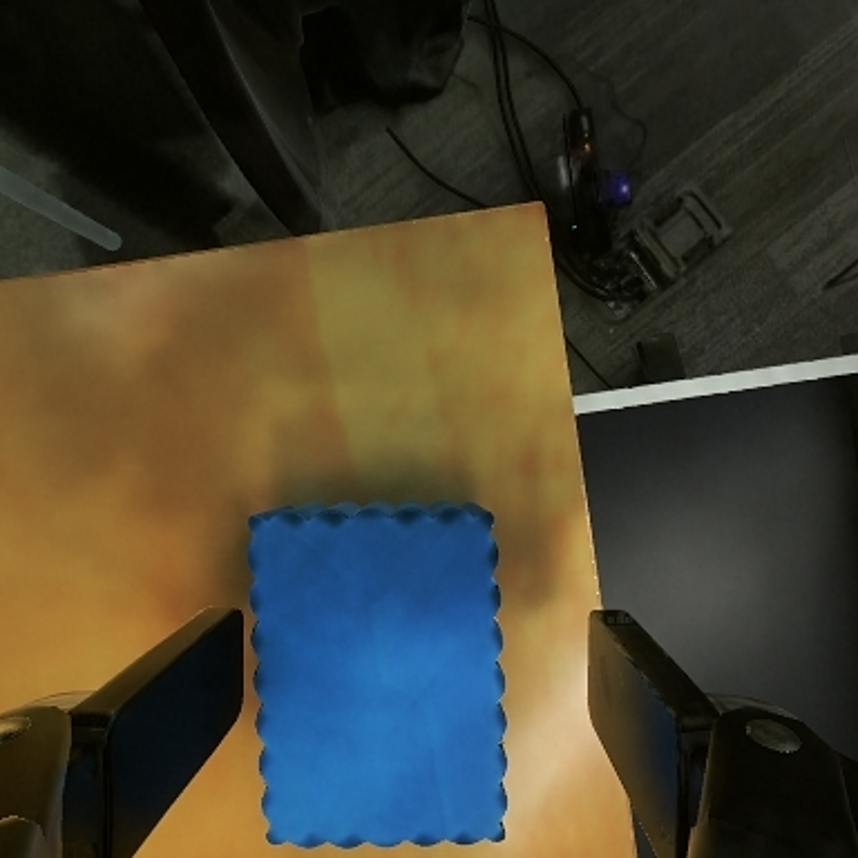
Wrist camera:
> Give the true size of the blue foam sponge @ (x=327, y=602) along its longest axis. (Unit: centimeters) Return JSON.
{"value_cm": 6.4}
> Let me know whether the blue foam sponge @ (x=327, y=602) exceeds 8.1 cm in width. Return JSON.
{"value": false}
